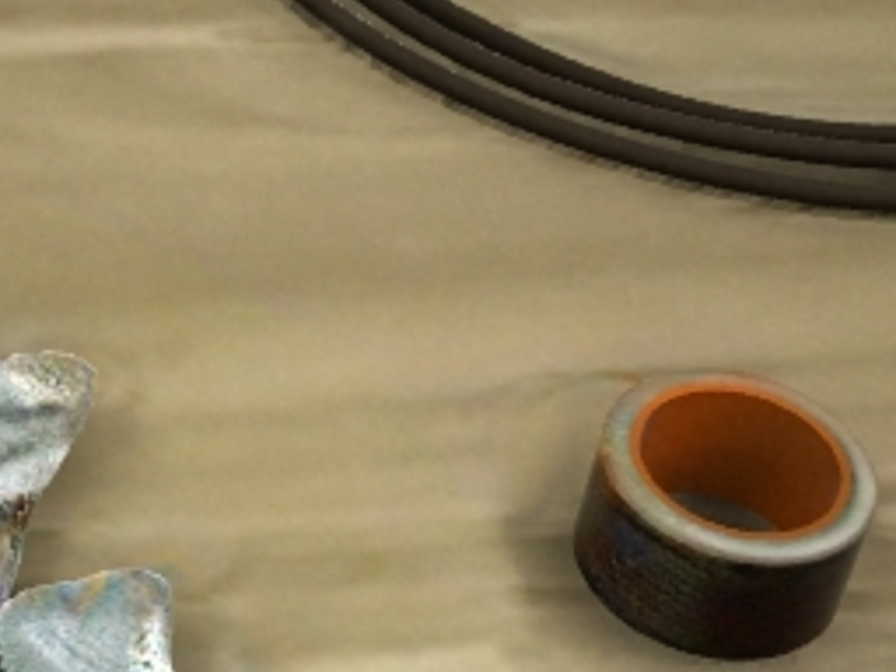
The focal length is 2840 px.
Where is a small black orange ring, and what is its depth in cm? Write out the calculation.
Pixel: (736, 582)
Edge pixels: (588, 469), (856, 559)
Size in pixels = √((856 − 588)² + (559 − 469)²) = 283 px
True size ≈ 4.4 cm
Distance from the camera = focal length × true size / size in pixels = 2840 × 4.4 / 283 = 44.2 cm
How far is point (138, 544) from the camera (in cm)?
46.9
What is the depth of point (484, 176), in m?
0.551
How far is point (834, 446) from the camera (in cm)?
46.6
